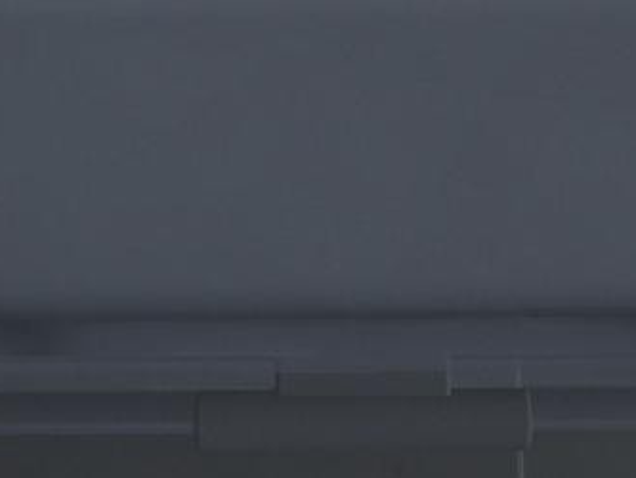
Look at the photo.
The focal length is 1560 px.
> Find the distance between the surface at (134,163) and the camera. Report lengths in centimetres.
About 8.3 centimetres.
> distance from camera to the surface at (94,209), in centimetres?
About 8.2 centimetres.
> How far is it from the surface at (342,165) over to the surface at (18,132), in centimetres?
About 1.7 centimetres.
> What is the depth value of the surface at (314,203), in centimetres?
About 8.2 centimetres.
> Check: the surface at (342,165) nearer than 11 centimetres to camera? Reply YES or NO.
YES.
> is the camera less than 15 centimetres away from the surface at (18,132)
Reply YES or NO.
YES.
> What's the straight distance from the surface at (314,203) over to the surface at (134,163), in centimetres?
About 1.0 centimetres.
> How far is the surface at (111,6) from me, looking through this camera, in centimetres?
About 8.4 centimetres.
